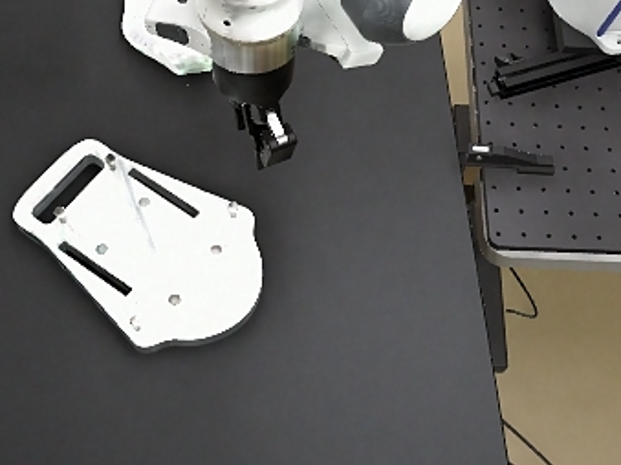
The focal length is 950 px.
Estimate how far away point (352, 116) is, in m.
1.165
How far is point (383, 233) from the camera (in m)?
1.086
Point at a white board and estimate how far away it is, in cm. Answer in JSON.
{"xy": [173, 295], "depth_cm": 100.0}
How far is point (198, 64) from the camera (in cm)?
114.4
